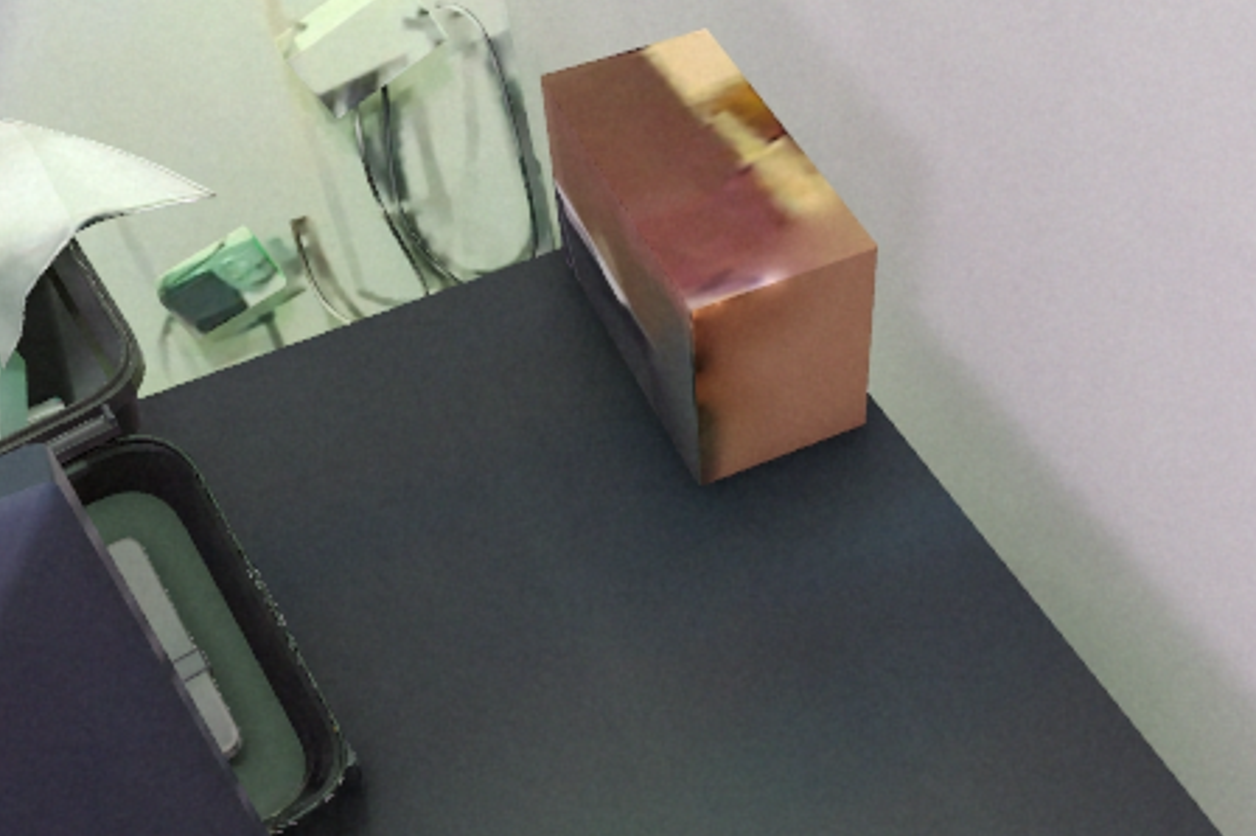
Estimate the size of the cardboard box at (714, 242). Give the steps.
Actual span ≈ 24.1 cm
Endpoints: (606, 56), (829, 437)
Span in pixels = √((829 − 606)² + (437 − 56)²) = 441 px
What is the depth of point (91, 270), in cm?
71.8
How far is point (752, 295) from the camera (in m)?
0.75
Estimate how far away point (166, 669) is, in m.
0.42
